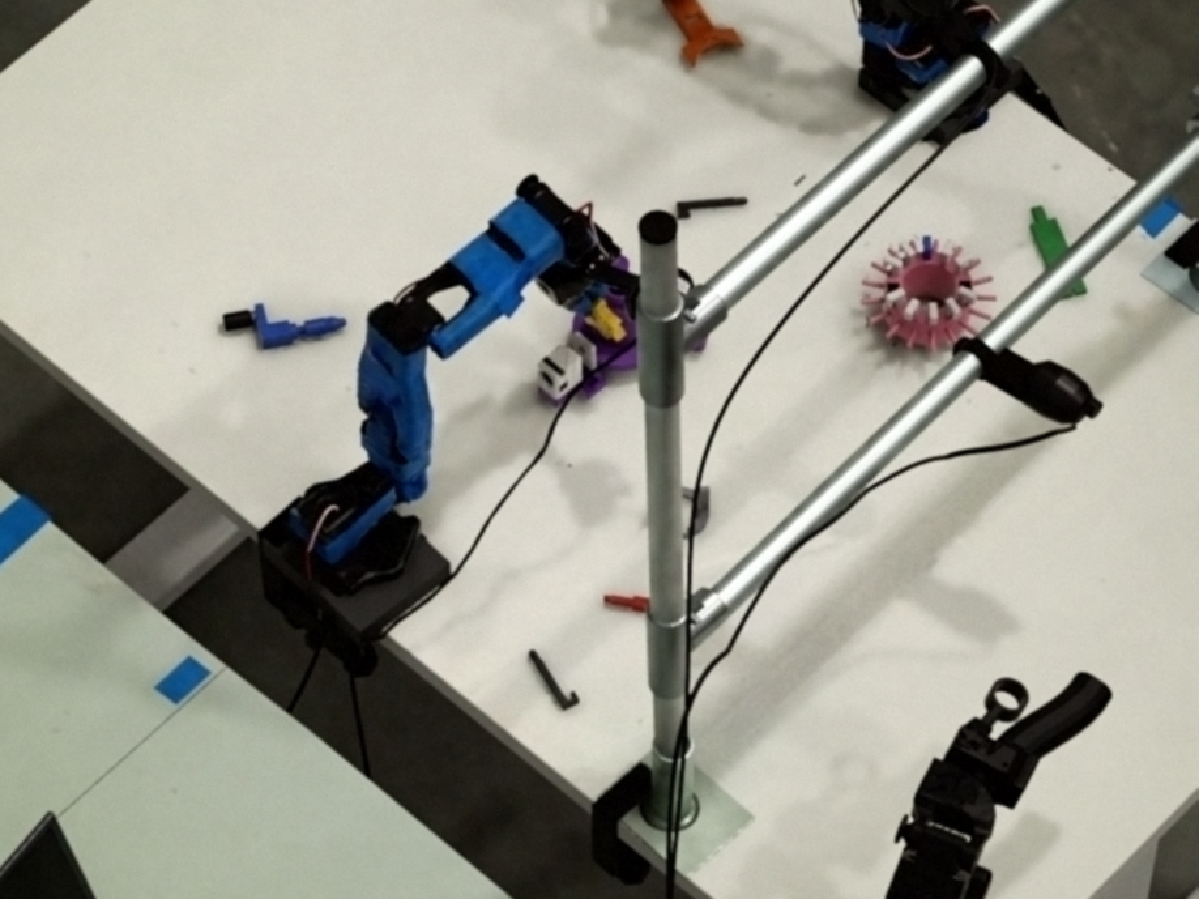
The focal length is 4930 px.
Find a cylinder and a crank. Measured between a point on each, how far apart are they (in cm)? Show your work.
Cylinder: pixel (938, 324), depth ≈ 410.0 cm
Crank: pixel (278, 339), depth ≈ 414.1 cm
Gap across the image ≈ 55.1 cm
Depth gap = 414.1 − 410.0 = 4.1 cm
Total distance = √(gap across the image² + depth gap²) = √(55.1² + 4.1²) = 55.3 cm
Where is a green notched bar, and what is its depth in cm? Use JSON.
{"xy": [1048, 248], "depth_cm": 418.7}
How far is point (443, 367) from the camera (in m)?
4.138
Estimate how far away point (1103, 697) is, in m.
3.769
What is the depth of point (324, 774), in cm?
392.4
